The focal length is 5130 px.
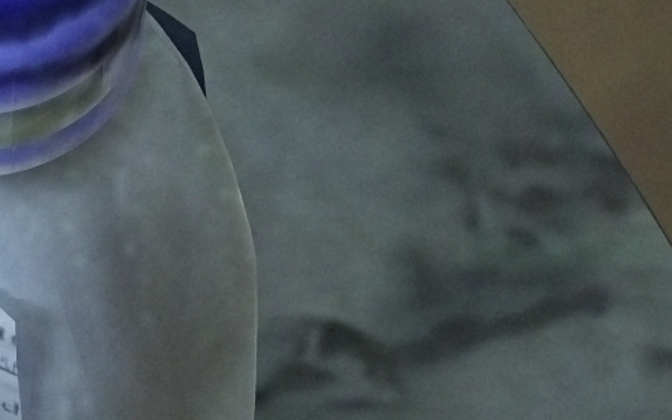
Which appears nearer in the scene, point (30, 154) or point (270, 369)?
point (30, 154)

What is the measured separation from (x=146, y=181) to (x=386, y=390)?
0.129m

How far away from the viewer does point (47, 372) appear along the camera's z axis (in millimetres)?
557

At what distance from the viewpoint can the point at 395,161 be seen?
70.7 centimetres

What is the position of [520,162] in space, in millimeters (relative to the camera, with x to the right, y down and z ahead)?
(25, -7, 708)

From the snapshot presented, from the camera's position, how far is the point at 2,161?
1.789 ft

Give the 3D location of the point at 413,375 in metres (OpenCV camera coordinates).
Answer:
(0.010, 0.022, 0.683)

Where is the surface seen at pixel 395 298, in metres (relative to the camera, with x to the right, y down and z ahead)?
(0.008, 0.012, 0.691)

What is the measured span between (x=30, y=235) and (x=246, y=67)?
0.168m

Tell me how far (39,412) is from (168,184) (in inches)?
1.12

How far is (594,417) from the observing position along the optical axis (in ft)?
2.232

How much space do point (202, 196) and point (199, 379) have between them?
0.069 ft

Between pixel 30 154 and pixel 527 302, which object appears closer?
pixel 30 154

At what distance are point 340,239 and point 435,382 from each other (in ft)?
0.089

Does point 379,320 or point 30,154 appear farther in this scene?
point 379,320

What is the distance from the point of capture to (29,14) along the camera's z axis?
53.8 centimetres

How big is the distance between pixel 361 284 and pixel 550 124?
4.0 centimetres

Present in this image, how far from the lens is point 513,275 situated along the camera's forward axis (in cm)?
69.5

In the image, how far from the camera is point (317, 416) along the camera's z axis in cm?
67.7

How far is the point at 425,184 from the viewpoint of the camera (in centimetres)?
70.5

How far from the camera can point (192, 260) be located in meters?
0.565
